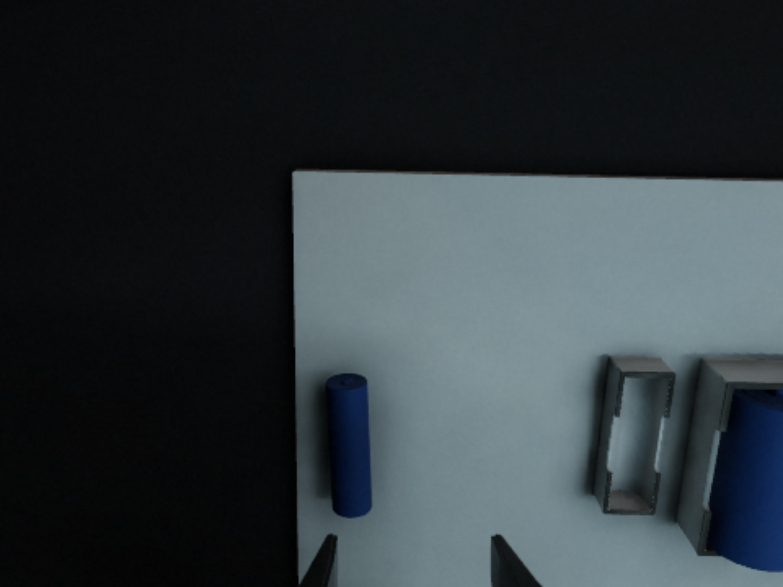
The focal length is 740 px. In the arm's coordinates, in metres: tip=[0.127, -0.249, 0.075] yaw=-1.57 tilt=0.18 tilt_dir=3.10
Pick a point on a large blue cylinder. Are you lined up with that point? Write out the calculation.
Large blue cylinder: at (760, 498)
Spot straight below the gripper: (407, 441)
Gap right in the image ≈ 0.113 m
Gap up in the image ≈ -0.003 m
Image right, in the arm's axes = (cos(yaw), sin(yaw)) = (cos(-1.57), sin(-1.57)) = (0.001, -1.000)
Image up, in the arm's axes = (-sin(yaw), cos(yaw)) = (1.000, 0.001)
Move = gap right × image right + gap up × image up = 0.113 × (0.001, -1.000) + (-0.003) × (1.000, 0.001) = (-0.003, -0.113) m
Goal = tip + move = (0.127, -0.249) + (-0.003, -0.113) = (0.124, -0.362) m
Distance to move = √((-0.003)² + (-0.113)²) = 0.113 m
Lined up (within 0.02 m)? 0.113 ≥ 0.02, so no
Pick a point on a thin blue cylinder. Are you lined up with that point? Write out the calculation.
Thin blue cylinder: at (354, 419)
Spot straight below the gripper: (407, 441)
Gap right in the image ≈ -0.019 m
Gap up in the image ≈ 0.016 m
Image right, in the arm's axes = (cos(yaw), sin(yaw)) = (cos(-1.57), sin(-1.57)) = (0.001, -1.000)
Image up, in the arm's axes = (-sin(yaw), cos(yaw)) = (1.000, 0.001)
Move = gap right × image right + gap up × image up = -0.019 × (0.001, -1.000) + 0.016 × (1.000, 0.001) = (0.016, 0.019) m
Goal = tip + move = (0.127, -0.249) + (0.016, 0.019) = (0.143, -0.230) m
Distance to move = √(0.016² + 0.019²) = 0.025 m
Lined up (within 0.02 m)? 0.025 ≥ 0.02, so no
